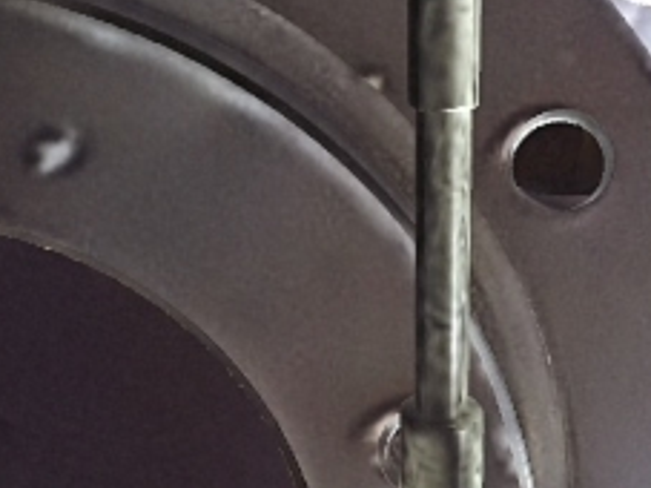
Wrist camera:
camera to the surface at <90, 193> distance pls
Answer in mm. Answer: 155 millimetres
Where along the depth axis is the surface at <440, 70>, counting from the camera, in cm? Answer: 12.1 centimetres
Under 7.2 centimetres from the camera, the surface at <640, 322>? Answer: nope
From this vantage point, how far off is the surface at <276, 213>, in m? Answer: 0.156 metres
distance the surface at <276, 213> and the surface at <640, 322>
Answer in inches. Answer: 2.6 inches
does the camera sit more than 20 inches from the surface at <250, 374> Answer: nope
